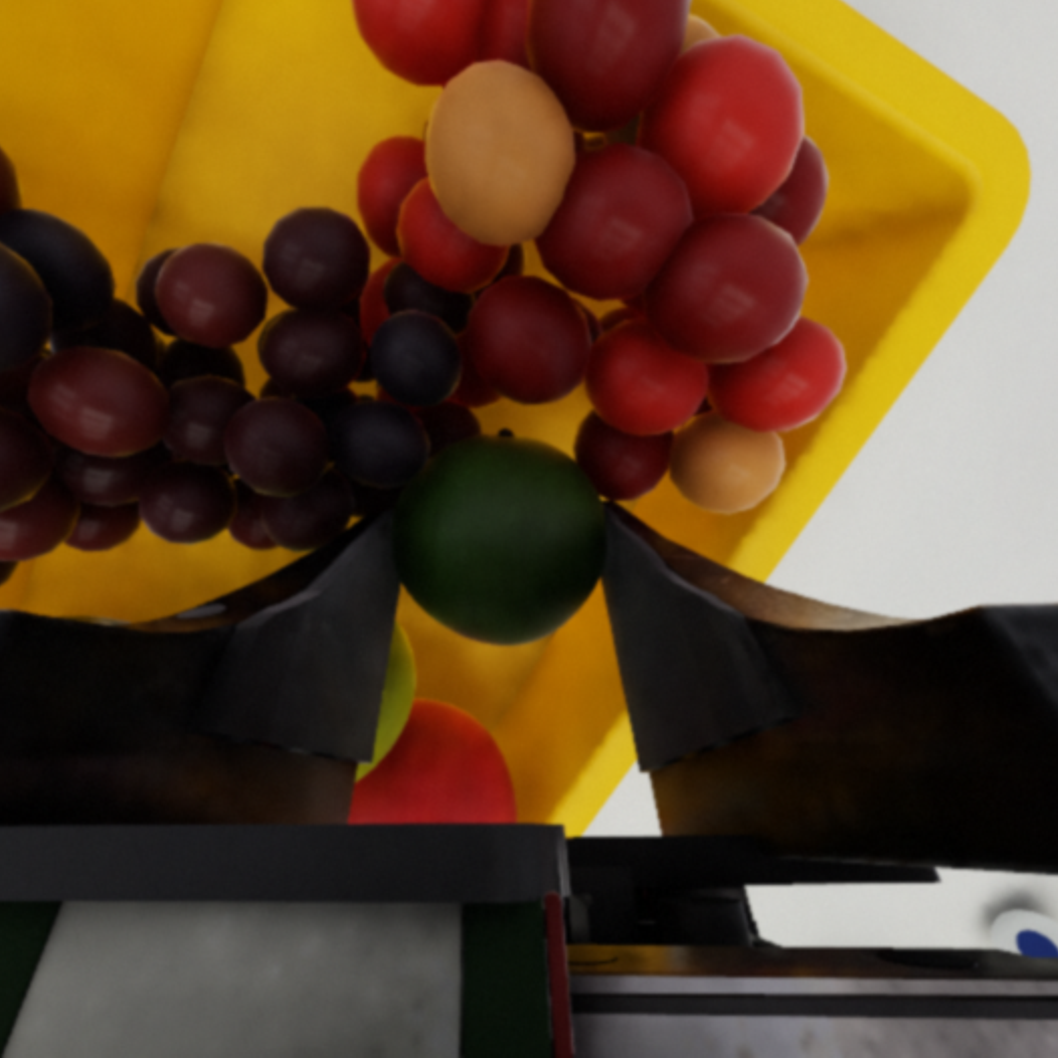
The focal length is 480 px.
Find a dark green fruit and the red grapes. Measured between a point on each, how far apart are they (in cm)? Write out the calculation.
Dark green fruit: pixel (525, 538), depth ≈ 11.1 cm
Red grapes: pixel (686, 274), depth ≈ 8.6 cm
Difference across the image ≈ 5.7 cm
Depth difference = 11.1 - 8.6 = 2.5 cm
Total distance = √(difference across the image² + depth difference²) = √(5.7² + 2.5²) = 6.2 cm
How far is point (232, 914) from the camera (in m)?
0.023
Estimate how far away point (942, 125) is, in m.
0.112
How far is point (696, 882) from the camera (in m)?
0.060
